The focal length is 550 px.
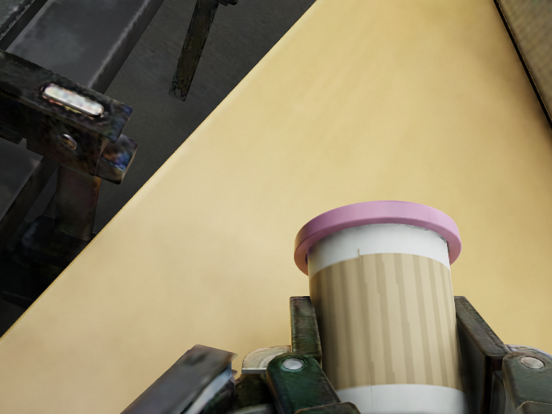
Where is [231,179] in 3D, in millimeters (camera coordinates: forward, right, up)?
(249, -20, 12)

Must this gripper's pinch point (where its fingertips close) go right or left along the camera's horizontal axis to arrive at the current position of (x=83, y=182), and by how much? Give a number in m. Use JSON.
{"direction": "left", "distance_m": 0.106}

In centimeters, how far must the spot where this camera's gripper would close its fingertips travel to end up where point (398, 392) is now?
3.9

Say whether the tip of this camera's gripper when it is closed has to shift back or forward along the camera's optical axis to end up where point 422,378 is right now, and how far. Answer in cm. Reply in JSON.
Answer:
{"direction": "back", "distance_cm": 3.7}

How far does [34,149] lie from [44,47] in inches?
2.92

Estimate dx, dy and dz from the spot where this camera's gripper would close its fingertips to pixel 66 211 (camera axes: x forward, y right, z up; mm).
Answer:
(71, -120, 34)

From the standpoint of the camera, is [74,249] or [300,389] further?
[74,249]

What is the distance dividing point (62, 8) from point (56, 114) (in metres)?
0.11

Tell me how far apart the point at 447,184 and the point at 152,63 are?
1.09 metres

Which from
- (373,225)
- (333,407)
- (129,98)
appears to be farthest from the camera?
(129,98)

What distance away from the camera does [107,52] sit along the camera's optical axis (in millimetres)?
259

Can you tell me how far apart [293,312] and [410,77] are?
232mm

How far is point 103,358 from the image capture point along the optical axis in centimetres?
19.1

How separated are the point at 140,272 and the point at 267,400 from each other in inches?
4.22

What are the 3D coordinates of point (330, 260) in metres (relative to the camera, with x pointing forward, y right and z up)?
(0.154, 0.015, -0.015)

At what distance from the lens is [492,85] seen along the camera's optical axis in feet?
1.22

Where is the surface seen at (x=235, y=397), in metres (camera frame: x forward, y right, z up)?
(0.119, -0.009, -0.041)

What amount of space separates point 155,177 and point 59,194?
3.9 centimetres

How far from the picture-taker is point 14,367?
0.18m

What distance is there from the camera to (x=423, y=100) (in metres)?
0.33

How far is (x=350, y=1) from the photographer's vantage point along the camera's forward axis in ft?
1.17

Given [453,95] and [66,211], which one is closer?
[66,211]

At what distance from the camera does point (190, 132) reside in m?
1.22

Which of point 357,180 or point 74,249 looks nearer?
point 74,249

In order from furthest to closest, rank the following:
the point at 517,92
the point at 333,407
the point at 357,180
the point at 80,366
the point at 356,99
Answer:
the point at 517,92, the point at 356,99, the point at 357,180, the point at 80,366, the point at 333,407

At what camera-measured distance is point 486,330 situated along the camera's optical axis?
141mm

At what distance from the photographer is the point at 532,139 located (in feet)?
1.18
